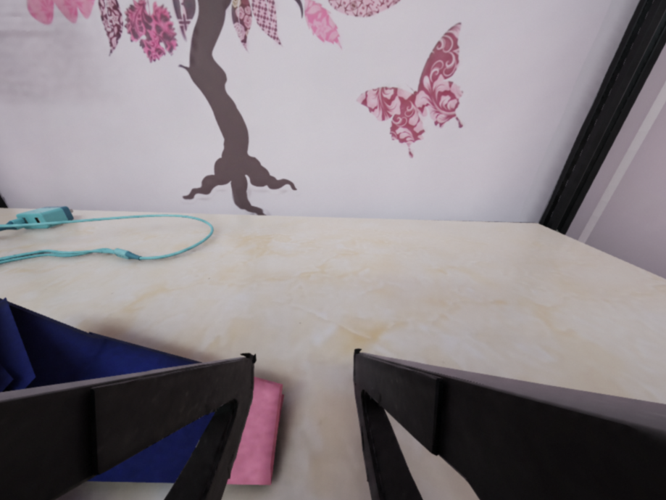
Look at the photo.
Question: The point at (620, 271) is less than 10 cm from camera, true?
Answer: No.

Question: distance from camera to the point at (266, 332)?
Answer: About 16.6 cm.

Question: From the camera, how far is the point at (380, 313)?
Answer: It's about 19.0 cm away.

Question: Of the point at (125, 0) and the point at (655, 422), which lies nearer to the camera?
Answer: the point at (655, 422)

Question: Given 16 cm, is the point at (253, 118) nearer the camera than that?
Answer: No.

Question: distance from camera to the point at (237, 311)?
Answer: The camera is 18.3 cm from the point at (237, 311).

